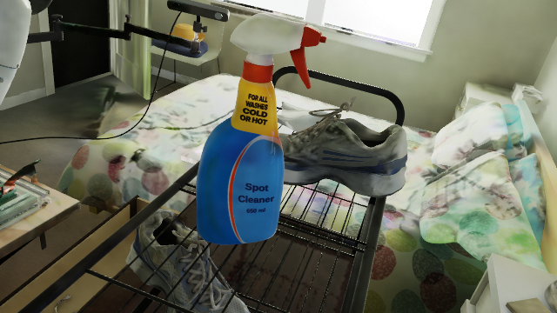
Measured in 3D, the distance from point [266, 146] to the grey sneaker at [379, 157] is 231 millimetres.
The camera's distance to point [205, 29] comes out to 1216 millimetres.
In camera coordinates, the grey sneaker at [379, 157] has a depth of 631 millimetres.
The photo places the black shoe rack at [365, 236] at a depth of 859 millimetres.
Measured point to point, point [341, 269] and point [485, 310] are 599 millimetres apart.
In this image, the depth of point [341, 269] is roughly 980 millimetres.
